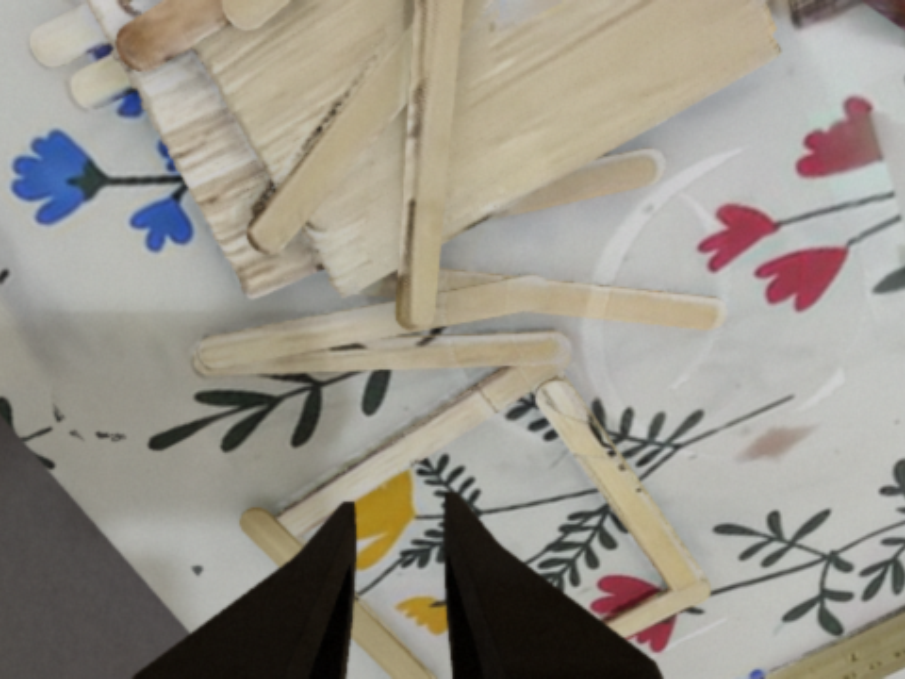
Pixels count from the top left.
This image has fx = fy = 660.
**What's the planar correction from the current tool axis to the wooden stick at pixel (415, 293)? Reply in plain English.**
Move the gripper 0.2 in to the right and 1.7 in up.

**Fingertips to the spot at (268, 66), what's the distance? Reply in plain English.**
4.3 in.

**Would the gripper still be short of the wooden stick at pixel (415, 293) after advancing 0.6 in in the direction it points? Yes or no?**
yes

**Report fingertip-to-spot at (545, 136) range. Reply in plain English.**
approx 3.8 in

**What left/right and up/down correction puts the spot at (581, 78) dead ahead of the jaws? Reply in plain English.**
Slide 1.7 in to the right and 3.7 in up.

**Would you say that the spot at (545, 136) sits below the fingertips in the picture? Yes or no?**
No.

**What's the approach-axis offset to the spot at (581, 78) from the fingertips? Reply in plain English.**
Looks like 1.6 in.

